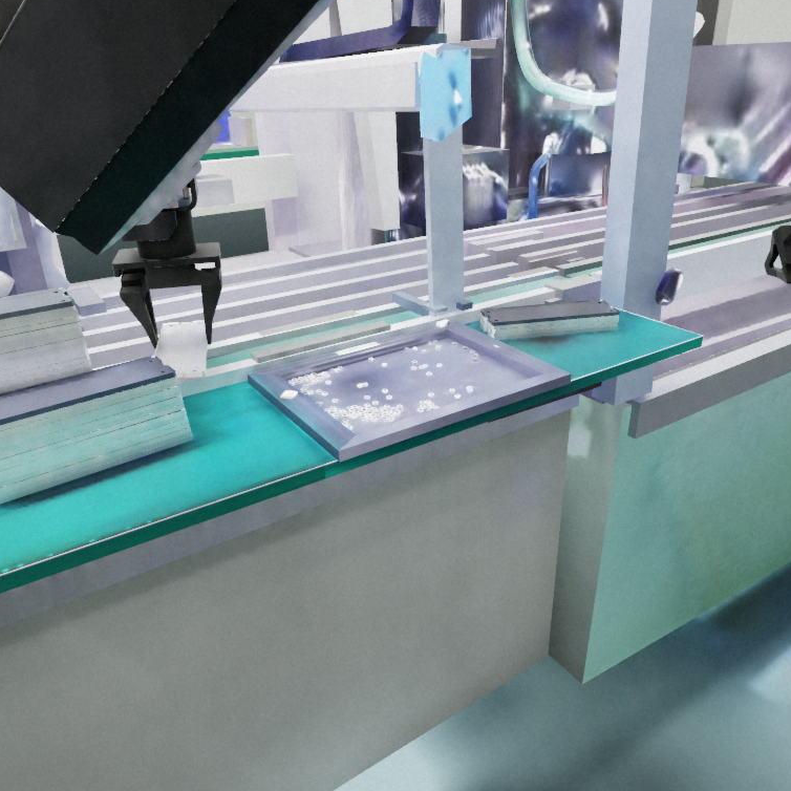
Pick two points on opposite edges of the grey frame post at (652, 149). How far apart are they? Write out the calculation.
Real size ≈ 9.2 cm
Edge pixels: (611, 145), (679, 153)
Apparent size = sqrt((679 - 611)^2 + (153 - 145)^2) = 68 px
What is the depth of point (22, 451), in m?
0.534
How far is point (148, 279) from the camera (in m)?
0.671
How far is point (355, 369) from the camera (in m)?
0.754
